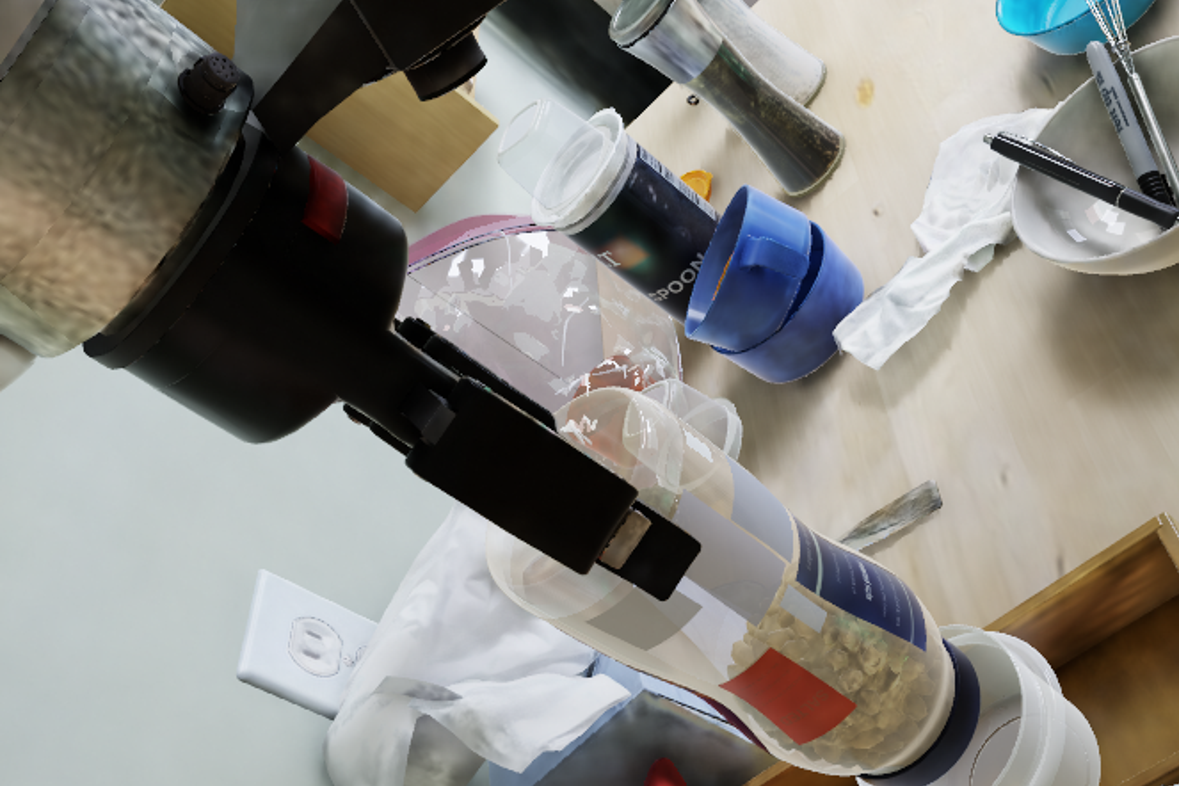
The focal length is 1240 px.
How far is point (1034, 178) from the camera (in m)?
0.685
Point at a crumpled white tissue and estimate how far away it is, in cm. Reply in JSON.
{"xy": [408, 724], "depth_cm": 55.7}
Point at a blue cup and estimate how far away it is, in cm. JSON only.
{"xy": [767, 278], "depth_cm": 76.3}
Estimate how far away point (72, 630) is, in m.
0.533
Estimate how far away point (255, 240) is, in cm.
29.7
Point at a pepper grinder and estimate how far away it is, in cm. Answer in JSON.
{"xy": [735, 93], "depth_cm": 88.5}
